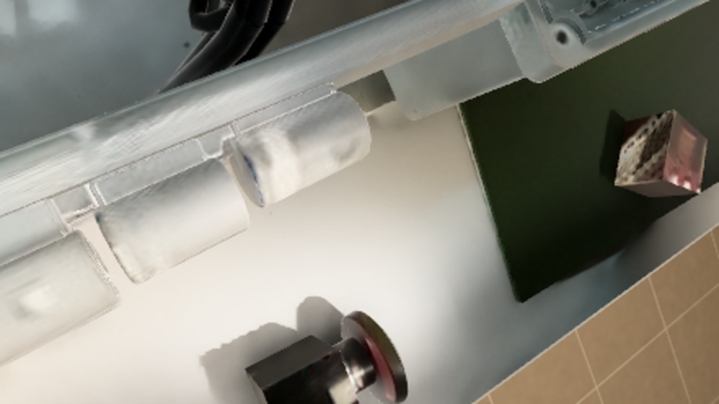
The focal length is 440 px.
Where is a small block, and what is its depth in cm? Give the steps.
Pixel: (652, 158)
Edge pixels: (655, 197), (669, 110)
Size in pixels = √((669 − 655)² + (197 − 110)²) = 88 px
True size ≈ 4.8 cm
Distance = focal length × true size / size in pixels = 440 × 4.8 / 88 = 24.0 cm
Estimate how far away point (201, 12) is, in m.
0.07
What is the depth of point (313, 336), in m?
0.18
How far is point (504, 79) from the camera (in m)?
0.12
